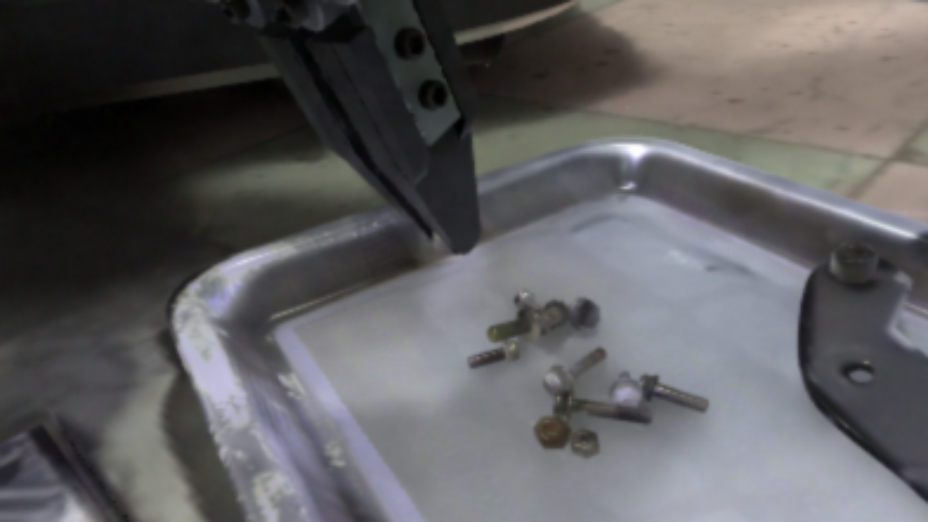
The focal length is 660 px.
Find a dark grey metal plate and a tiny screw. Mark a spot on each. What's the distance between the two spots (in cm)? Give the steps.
Dark grey metal plate: pixel (870, 296), depth ≈ 18.6 cm
Tiny screw: pixel (565, 402), depth ≈ 17.1 cm
Gap across the image ≈ 9.3 cm
Depth gap = 18.6 - 17.1 = 1.5 cm
Total distance = sqrt(gap across the image^2 + depth gap^2) = sqrt(9.3^2 + 1.5^2) = 9.4 cm
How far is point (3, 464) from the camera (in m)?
0.194
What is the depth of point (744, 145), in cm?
31.5
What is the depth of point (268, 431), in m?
0.165
